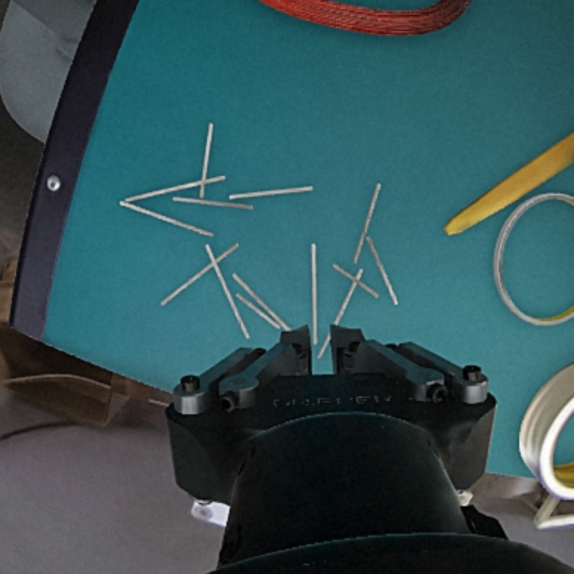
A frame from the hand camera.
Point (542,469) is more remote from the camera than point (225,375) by 108 mm.
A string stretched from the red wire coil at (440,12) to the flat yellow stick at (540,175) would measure 111 mm.
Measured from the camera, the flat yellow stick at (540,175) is 231 mm away.
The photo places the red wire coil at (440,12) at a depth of 207 mm.
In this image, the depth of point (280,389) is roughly 132 mm.
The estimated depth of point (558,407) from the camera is 236 mm.
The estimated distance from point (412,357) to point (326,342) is 116 mm.
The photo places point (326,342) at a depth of 255 mm.
